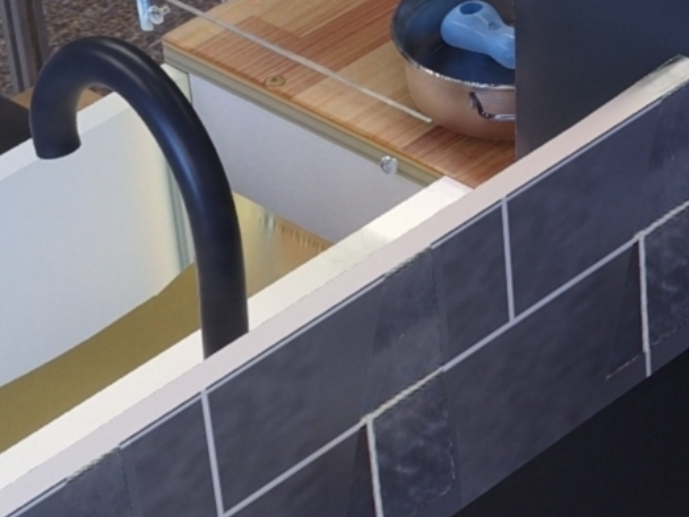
In this image, the depth of the spot at pixel [99, 12] is roughly 7.7 feet.
In this image, the depth of the spot at pixel [106, 13] is roughly 7.6 feet.
The spot at pixel [664, 449] lies at roughly 3.7 feet from the camera.
The spot at pixel [431, 37] sits 4.0 feet from the camera.
From where the picture was taken, the spot at pixel [244, 144] is about 4.1 feet away.
From the spot at pixel [431, 37] to the spot at pixel [21, 100] it is 2.4 feet.
